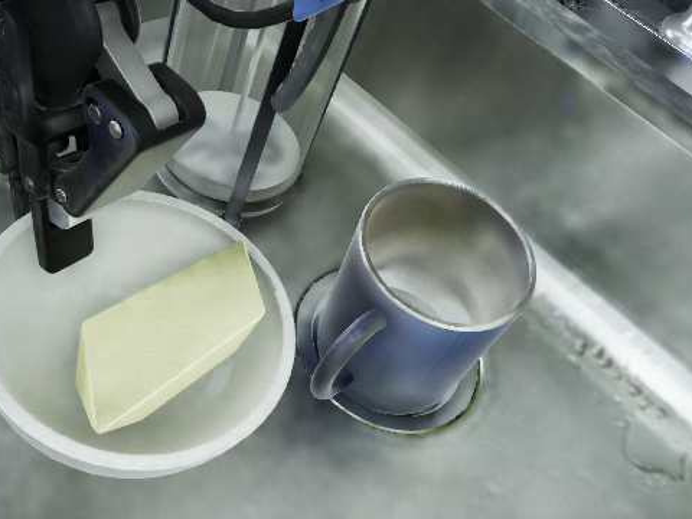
* **closer one (pixel (x=18, y=346), the dark blue mug at (x=420, y=258)):** Pixel (x=18, y=346)
* **range to the yellow sponge at (x=157, y=345):** 0.247 metres
* **range offset pixel (x=283, y=274) behind pixel (x=255, y=319):** 0.166 metres
* **real distance the yellow sponge at (x=157, y=345) to the dark blue mug at (x=420, y=258):** 0.203 metres
* **measured depth of pixel (x=477, y=203):** 0.371 metres
* **point-to-point distance pixel (x=339, y=420)–pixel (x=39, y=16):** 0.247 metres
* **pixel (x=339, y=420) camera distance:** 0.372 metres
